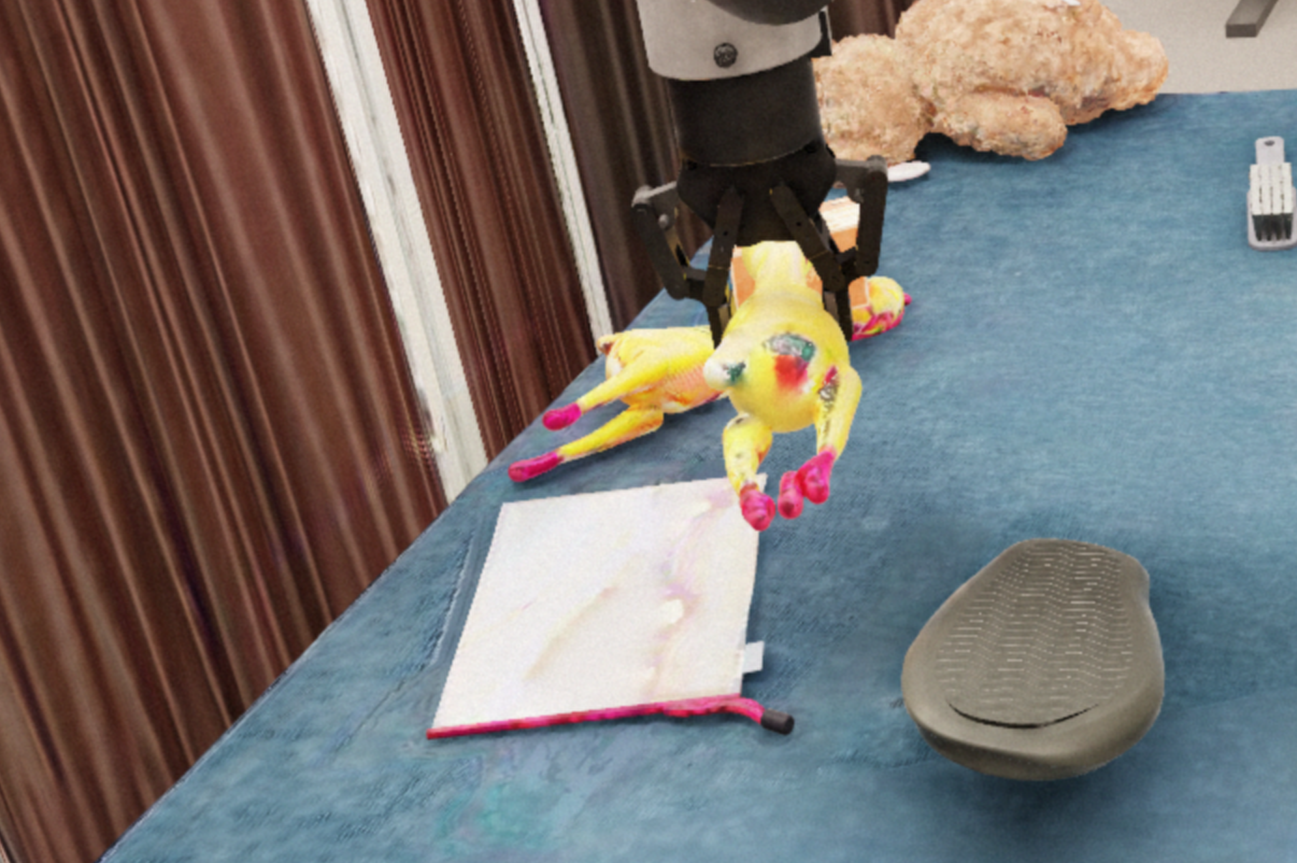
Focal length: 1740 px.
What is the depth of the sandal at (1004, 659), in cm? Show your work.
Actual size ≈ 12.1 cm
Edge pixels: (904, 659), (1161, 659)
Size in pixels = 1161 - 904 = 257 px
Depth = focal length · actual size / size in pixels = 1740 · 12.1 / 257 = 81.9 cm
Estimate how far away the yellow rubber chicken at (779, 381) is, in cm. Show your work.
Actual size ≈ 6.3 cm
Edge pixels: (729, 394), (848, 365)
Size in pixels = √((848 - 729)² + (394 - 365)²) = 122 px
Depth = focal length · actual size / size in pixels = 1740 · 6.3 / 122 = 89.9 cm
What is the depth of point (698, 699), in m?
0.94
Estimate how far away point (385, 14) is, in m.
1.43
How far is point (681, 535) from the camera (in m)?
1.10
